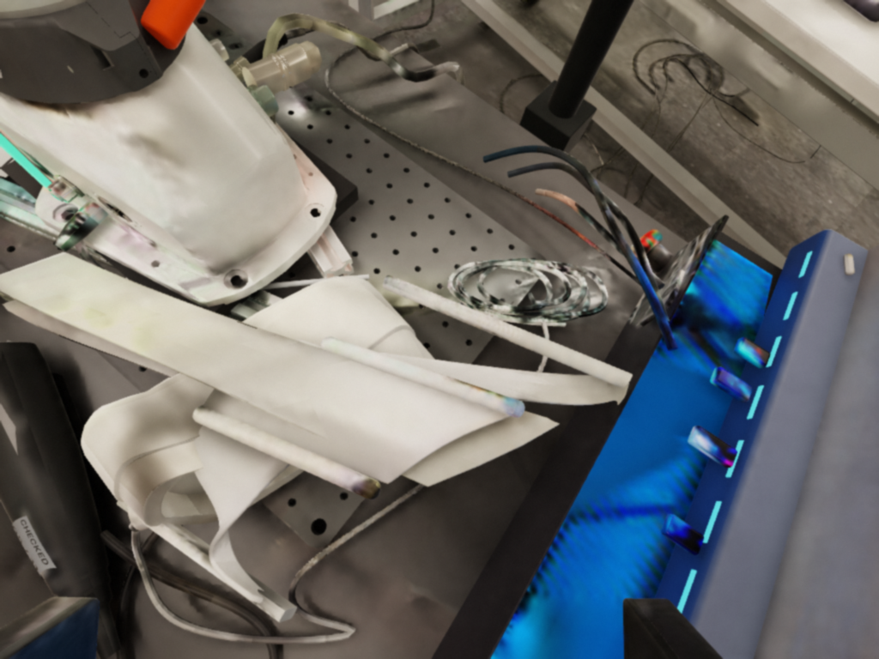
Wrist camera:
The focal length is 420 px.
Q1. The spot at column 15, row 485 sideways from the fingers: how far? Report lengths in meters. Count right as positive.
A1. -0.247

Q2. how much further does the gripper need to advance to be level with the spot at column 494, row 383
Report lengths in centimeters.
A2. 16.2

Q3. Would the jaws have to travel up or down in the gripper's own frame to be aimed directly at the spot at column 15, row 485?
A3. down

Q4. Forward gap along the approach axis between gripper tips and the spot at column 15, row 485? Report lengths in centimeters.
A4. 17.6

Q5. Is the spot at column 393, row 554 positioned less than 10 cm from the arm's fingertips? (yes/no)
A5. No.

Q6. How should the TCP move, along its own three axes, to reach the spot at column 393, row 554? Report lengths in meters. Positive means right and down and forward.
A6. [-0.020, 0.095, 0.227]

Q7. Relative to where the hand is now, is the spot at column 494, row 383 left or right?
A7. right

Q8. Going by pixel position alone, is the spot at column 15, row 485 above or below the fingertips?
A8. Above.

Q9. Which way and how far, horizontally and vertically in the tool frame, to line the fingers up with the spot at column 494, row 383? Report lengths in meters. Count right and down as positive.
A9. [0.046, -0.033]

